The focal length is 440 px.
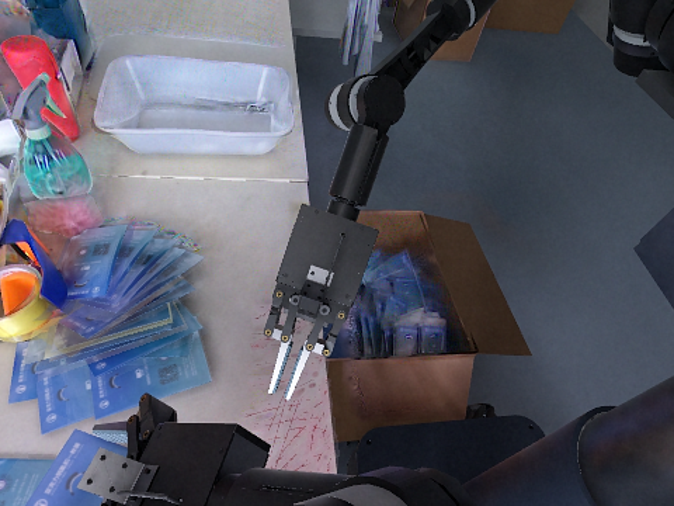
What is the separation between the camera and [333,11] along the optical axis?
2003mm

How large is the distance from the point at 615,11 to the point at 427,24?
0.20m

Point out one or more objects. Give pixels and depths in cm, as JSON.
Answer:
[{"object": "blue tape dispenser", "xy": [55, 290], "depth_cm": 58.4}, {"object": "white plastic bin", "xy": [177, 117], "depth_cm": 90.0}, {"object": "green clear plastic spray bottle", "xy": [45, 163], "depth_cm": 66.5}]

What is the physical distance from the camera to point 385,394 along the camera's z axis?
42.76 inches

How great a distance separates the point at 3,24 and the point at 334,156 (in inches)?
55.18

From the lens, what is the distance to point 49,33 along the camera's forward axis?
86.1 cm

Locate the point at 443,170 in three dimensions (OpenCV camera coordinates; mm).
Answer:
(517, -398, 2108)

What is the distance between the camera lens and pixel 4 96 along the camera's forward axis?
2.413 feet

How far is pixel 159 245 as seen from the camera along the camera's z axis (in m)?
0.67

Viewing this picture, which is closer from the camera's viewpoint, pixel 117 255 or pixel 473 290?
pixel 117 255

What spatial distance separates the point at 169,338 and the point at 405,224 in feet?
3.12

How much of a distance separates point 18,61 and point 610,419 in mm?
924

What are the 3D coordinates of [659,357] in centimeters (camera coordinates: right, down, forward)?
(121.0, 39.2, 160.2)

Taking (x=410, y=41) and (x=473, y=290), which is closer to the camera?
(x=410, y=41)

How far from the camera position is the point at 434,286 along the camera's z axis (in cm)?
129.7

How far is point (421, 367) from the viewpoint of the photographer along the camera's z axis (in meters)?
1.08

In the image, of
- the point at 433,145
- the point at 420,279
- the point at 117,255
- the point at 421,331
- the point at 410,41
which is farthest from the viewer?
the point at 433,145

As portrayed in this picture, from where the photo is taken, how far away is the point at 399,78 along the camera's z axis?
542 millimetres
